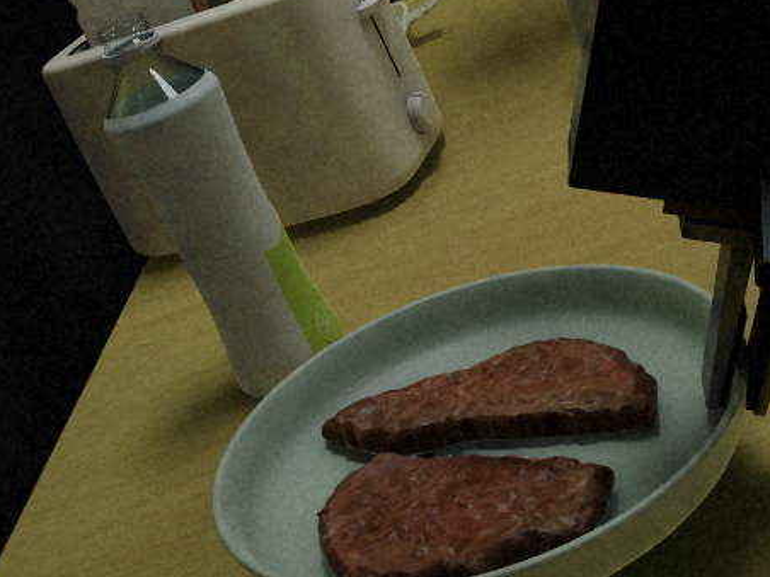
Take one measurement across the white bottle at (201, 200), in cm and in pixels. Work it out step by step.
Actual size ≈ 5.4 cm
Endpoints: (162, 222), (255, 173)
Size in pixels = √((255 - 162)² + (222 - 173)²) = 105 px
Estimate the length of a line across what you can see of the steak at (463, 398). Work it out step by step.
Actual size ≈ 13.7 cm
Endpoints: (337, 413), (654, 377)
Size in pixels = √((654 - 337)² + (413 - 377)²) = 319 px
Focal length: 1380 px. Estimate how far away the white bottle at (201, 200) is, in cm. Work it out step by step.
Distance from the camera = focal length · actual size / size in pixels = 1380 · 5.4 / 105 = 71.0 cm
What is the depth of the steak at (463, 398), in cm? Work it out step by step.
Distance from the camera = focal length · actual size / size in pixels = 1380 · 13.7 / 319 = 59.3 cm
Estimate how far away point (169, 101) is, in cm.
68.2
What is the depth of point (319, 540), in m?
0.509
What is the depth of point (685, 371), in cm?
55.1
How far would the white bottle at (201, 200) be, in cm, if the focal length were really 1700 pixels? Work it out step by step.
Distance from the camera = focal length · actual size / size in pixels = 1700 · 5.4 / 105 = 87.4 cm
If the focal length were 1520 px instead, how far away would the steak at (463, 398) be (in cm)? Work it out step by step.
Distance from the camera = focal length · actual size / size in pixels = 1520 · 13.7 / 319 = 65.3 cm
